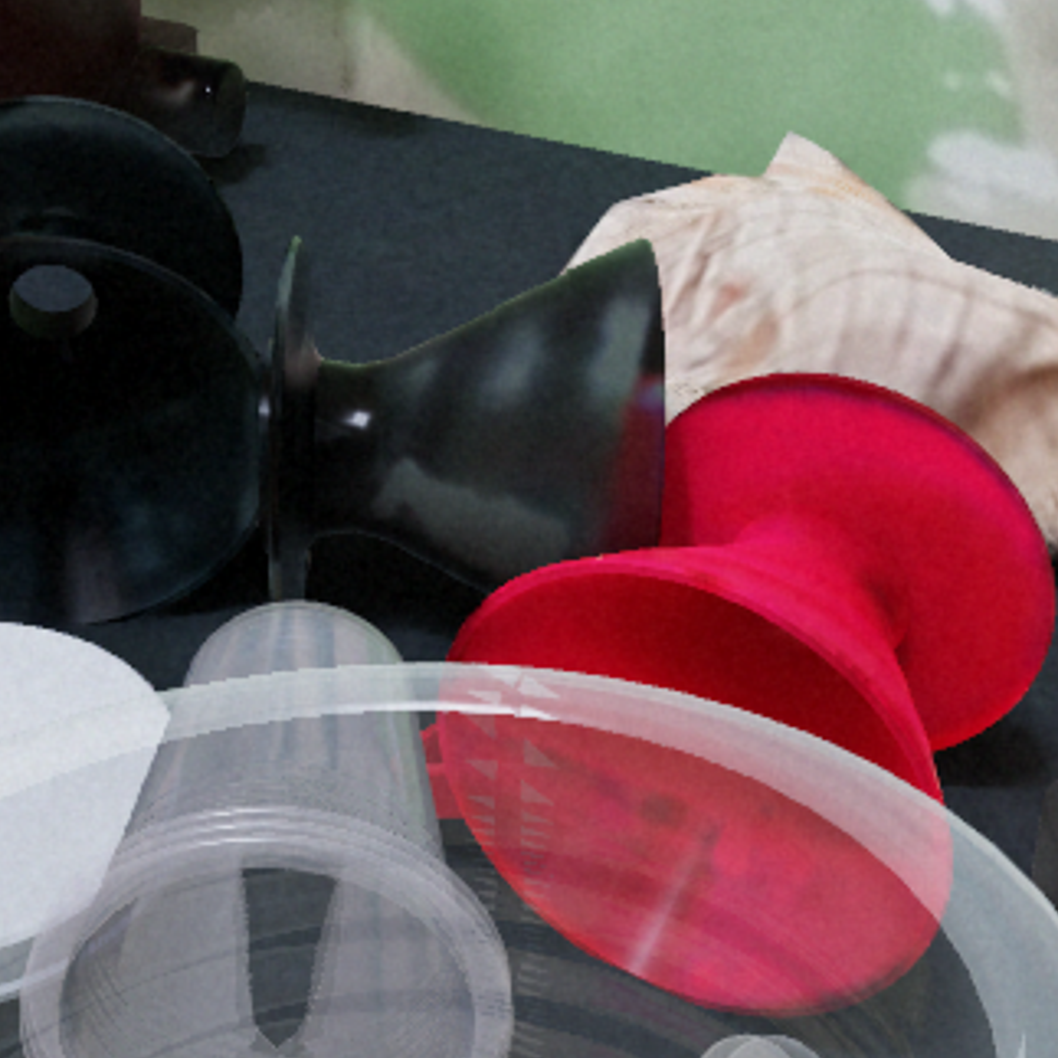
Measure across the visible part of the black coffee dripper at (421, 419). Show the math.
Real size ≈ 7.3 cm
Edges: (258, 419), (664, 419)
Size in pixels = 664 − 258 = 406 px
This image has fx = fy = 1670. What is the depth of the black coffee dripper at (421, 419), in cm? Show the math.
Depth = focal length × real size ÷ size in pixels = 1670 × 7.3 ÷ 406 = 30.0 cm
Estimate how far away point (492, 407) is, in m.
0.32
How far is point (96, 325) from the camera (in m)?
0.38
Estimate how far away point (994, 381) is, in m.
0.36
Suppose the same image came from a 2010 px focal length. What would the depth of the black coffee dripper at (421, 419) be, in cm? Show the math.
Depth = focal length × real size ÷ size in pixels = 2010 × 7.3 ÷ 406 = 36.1 cm
